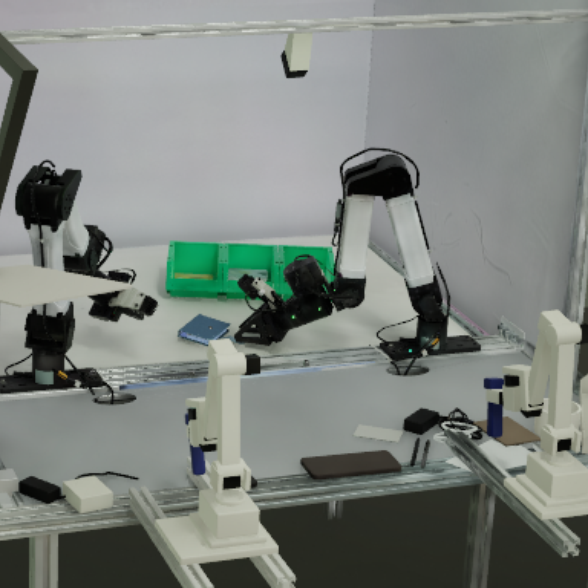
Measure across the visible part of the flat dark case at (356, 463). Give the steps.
Physical span ≈ 17.1 cm
Edges: (304, 469), (396, 460)
Apparent span = √((396 - 304)² + (469 - 460)²) = 92 px
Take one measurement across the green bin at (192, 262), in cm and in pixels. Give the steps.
Physical span ≈ 12.2 cm
Edges: (166, 268), (223, 270)
Apparent span = √((223 - 166)² + (270 - 268)²) = 57 px
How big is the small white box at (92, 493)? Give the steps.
Physical span ≈ 8.2 cm
Edges: (64, 499), (110, 490)
Apparent span = √((110 - 64)² + (499 - 490)²) = 47 px
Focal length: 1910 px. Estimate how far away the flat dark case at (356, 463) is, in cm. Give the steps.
Depth = focal length × physical span / apparent span = 1910 × 17.1 / 92 = 355.0 cm
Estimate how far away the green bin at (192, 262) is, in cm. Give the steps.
Depth = focal length × physical span / apparent span = 1910 × 12.2 / 57 = 408.8 cm
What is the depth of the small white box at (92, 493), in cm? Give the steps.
Depth = focal length × physical span / apparent span = 1910 × 8.2 / 47 = 333.2 cm
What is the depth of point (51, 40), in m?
3.174
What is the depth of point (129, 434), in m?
3.465
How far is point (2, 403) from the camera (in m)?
3.574
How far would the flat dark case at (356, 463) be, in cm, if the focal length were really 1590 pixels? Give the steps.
Depth = focal length × physical span / apparent span = 1590 × 17.1 / 92 = 295.5 cm
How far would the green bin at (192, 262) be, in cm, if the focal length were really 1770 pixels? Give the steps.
Depth = focal length × physical span / apparent span = 1770 × 12.2 / 57 = 378.8 cm
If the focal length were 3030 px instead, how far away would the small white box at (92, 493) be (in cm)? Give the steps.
Depth = focal length × physical span / apparent span = 3030 × 8.2 / 47 = 528.6 cm
